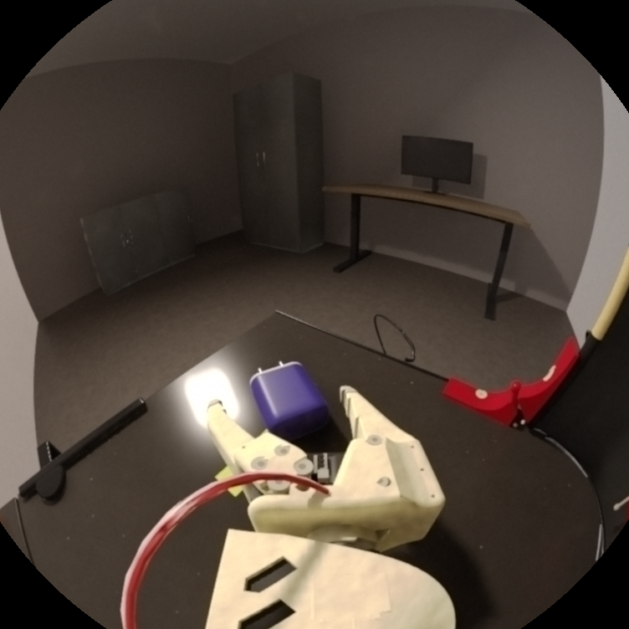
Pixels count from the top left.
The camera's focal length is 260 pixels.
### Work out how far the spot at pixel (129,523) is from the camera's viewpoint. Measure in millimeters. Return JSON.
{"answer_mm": 97}

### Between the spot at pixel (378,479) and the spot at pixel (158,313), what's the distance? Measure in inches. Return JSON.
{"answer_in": 81.3}

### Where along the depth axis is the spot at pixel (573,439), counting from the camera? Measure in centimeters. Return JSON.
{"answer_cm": 11.9}

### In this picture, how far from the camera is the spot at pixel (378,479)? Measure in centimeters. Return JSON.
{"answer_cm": 6.7}

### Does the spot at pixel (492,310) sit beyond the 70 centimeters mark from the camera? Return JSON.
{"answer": true}

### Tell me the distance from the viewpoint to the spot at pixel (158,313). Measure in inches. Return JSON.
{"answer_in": 68.3}

